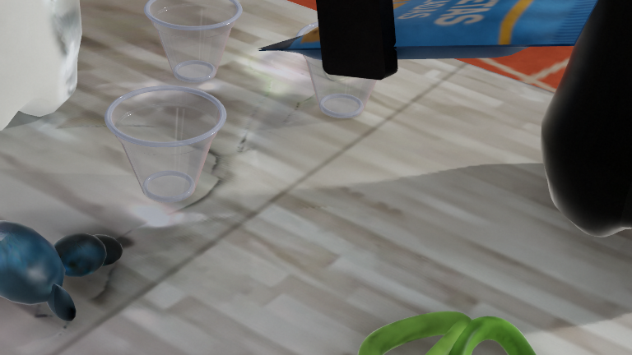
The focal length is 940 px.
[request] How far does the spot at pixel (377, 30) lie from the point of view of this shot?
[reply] 10.2 inches
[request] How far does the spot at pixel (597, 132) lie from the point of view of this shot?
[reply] 15.0 inches
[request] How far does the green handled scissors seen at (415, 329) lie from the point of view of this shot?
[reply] 13.9 inches
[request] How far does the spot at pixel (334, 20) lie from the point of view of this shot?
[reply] 10.5 inches
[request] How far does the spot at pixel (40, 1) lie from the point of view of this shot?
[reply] 16.9 inches
